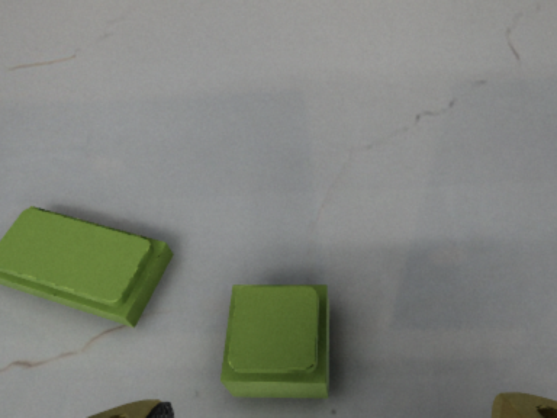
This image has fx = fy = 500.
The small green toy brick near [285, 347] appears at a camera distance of 15 cm.
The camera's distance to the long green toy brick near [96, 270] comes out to 18 cm.
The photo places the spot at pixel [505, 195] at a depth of 20 cm.
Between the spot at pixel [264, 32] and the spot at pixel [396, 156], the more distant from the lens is the spot at pixel [264, 32].
